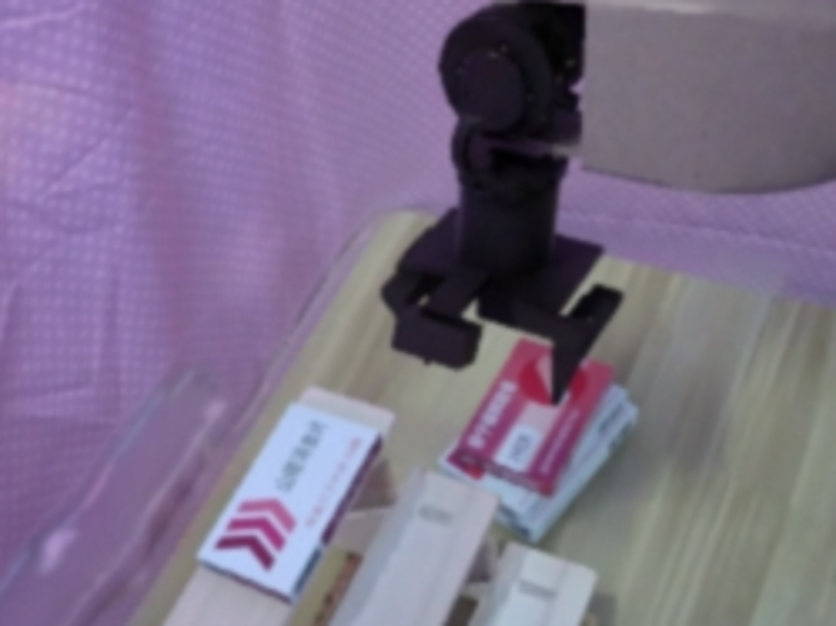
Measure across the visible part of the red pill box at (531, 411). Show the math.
Actual size ≈ 7.9 cm
Edge pixels: (488, 389), (581, 438)
Size in pixels = √((581 - 488)² + (438 - 389)²) = 105 px
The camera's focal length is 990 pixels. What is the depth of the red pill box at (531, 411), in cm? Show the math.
Depth = focal length · actual size / size in pixels = 990 · 7.9 / 105 = 74.5 cm
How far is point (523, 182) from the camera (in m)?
0.528
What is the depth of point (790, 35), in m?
0.409
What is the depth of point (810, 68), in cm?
41.4
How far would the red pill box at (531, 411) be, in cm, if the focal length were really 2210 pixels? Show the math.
Depth = focal length · actual size / size in pixels = 2210 · 7.9 / 105 = 166.3 cm
